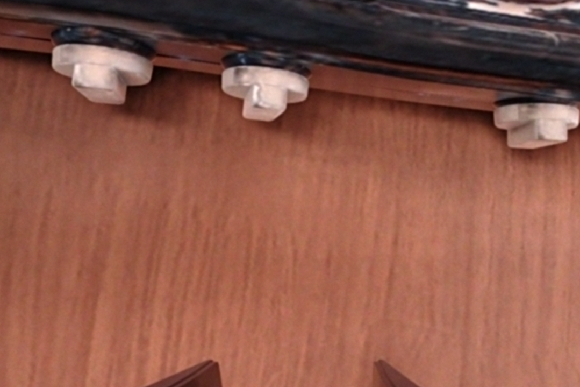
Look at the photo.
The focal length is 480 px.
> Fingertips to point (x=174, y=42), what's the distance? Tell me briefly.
Looks like 3.6 in.
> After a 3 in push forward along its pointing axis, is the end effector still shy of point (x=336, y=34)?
no
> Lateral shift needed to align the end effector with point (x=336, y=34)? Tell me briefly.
Around 0.4 in to the right.
